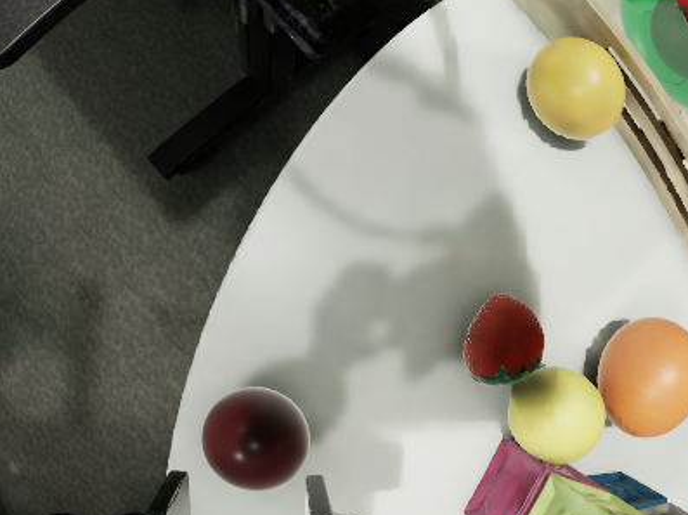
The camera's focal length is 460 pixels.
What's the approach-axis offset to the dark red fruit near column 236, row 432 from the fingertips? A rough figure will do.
0.04 m
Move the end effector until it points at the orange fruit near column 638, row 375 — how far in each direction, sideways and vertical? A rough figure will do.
right 0.20 m, then up 0.03 m
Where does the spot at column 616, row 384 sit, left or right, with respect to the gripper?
right
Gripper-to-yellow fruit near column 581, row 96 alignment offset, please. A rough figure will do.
right 0.17 m, then up 0.18 m
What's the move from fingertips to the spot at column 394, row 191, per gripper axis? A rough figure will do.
right 0.08 m, then up 0.13 m, then forward 0.09 m
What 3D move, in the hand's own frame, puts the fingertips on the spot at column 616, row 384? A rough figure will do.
right 0.20 m, then up 0.02 m, then forward 0.05 m
